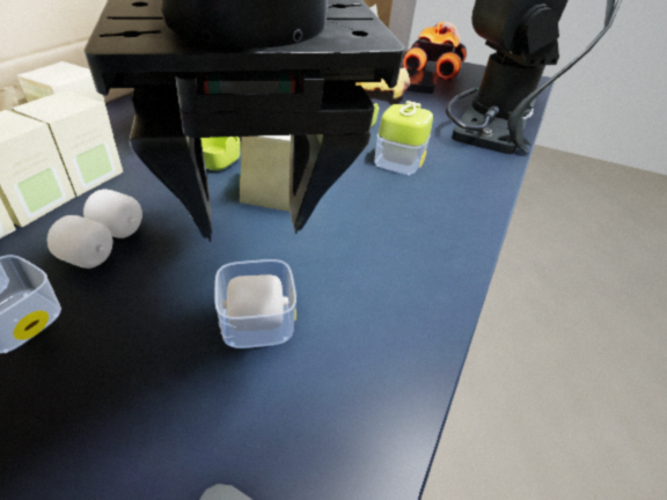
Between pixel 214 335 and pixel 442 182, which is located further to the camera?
pixel 442 182

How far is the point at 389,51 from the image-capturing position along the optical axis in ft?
0.451

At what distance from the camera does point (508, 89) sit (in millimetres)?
494

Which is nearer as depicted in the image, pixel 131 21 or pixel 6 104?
pixel 131 21

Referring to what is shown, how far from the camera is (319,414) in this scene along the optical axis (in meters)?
0.220

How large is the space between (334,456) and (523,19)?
1.456 ft

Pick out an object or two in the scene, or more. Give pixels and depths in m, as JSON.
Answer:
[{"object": "orange toy vehicle", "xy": [449, 57], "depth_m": 0.624}]

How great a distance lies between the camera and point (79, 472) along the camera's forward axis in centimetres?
18.7

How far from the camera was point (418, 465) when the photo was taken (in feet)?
0.675

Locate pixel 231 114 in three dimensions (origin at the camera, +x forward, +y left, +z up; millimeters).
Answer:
(137, 34, 45)

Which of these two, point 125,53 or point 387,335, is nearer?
point 125,53

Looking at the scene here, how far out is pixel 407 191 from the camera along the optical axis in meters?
0.396

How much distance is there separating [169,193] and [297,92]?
0.863ft

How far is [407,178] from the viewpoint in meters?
0.414

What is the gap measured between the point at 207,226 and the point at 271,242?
130 millimetres

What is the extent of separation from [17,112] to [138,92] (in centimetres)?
26.2

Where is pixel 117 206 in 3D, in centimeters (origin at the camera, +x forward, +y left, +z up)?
(29.5, 15.8, 3.2)

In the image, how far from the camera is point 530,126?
0.529 metres
